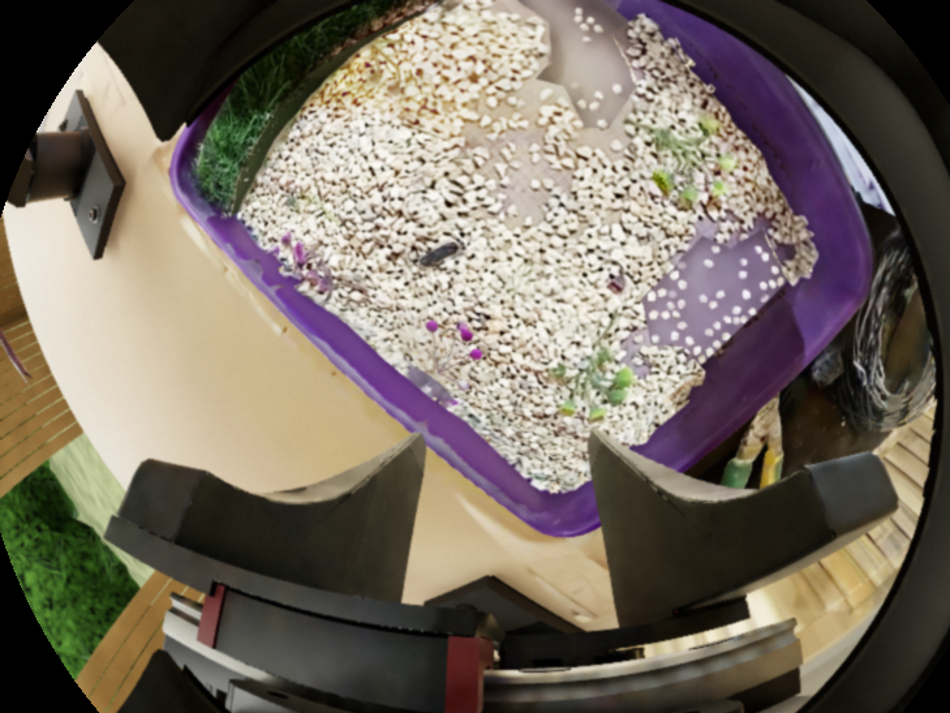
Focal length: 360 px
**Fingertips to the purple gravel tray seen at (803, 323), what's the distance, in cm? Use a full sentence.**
From the fingertips, the distance to the purple gravel tray seen at (803, 323) comes to 15.2 cm.

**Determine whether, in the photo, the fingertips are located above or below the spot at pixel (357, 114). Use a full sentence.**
The fingertips appear below the spot at pixel (357, 114) in the photo.

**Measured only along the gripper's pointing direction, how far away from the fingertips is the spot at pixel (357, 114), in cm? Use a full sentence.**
The remaining forward travel before the fingers are even with the spot at pixel (357, 114) is 8.0 cm.

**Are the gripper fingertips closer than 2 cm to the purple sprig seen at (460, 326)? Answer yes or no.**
no

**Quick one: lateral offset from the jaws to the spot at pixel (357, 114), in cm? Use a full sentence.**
The left-right offset of the spot at pixel (357, 114) with respect to the end effector is 6.5 cm to the left.

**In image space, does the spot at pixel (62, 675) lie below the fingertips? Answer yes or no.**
Yes.

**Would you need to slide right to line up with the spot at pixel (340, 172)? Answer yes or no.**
no

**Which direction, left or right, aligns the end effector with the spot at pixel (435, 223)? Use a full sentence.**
To center on the spot at pixel (435, 223), the arm must translate left.

